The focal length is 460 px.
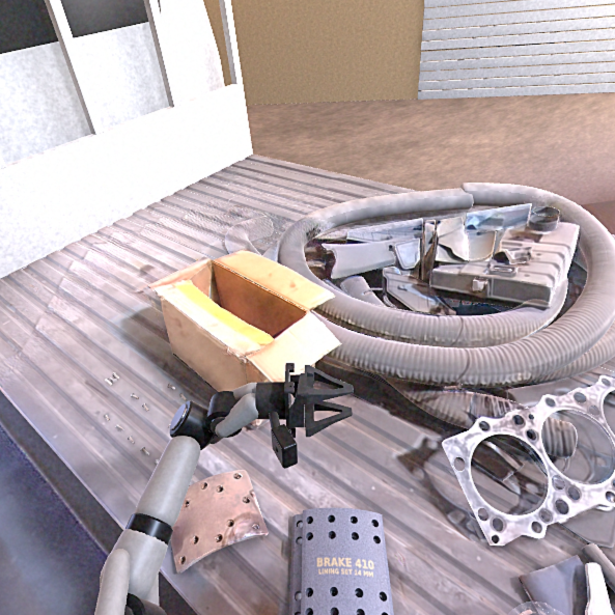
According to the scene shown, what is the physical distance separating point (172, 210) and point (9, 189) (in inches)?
25.97

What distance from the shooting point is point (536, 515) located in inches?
35.27

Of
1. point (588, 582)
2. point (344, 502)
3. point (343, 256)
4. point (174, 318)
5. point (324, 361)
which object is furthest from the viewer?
point (343, 256)

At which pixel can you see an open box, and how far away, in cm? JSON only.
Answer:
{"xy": [227, 352], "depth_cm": 103.6}

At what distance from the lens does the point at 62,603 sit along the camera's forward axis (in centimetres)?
141.2

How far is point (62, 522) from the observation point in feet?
5.291

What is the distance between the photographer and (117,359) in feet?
4.390

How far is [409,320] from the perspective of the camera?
1114mm

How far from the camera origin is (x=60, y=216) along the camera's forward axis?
183.5 centimetres

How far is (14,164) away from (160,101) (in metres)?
0.762

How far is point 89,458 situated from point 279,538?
19.65 inches

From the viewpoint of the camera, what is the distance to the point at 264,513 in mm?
951

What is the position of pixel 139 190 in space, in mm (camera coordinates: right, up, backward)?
(-789, 551, -2083)

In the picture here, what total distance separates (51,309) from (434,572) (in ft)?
4.626

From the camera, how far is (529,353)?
3.350 feet

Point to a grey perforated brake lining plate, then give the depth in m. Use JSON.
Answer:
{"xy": [358, 569], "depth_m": 0.821}

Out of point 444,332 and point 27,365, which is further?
point 27,365

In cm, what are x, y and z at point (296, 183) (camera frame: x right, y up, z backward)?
(-6.0, 61.6, -223.4)

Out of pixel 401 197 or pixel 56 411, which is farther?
pixel 401 197
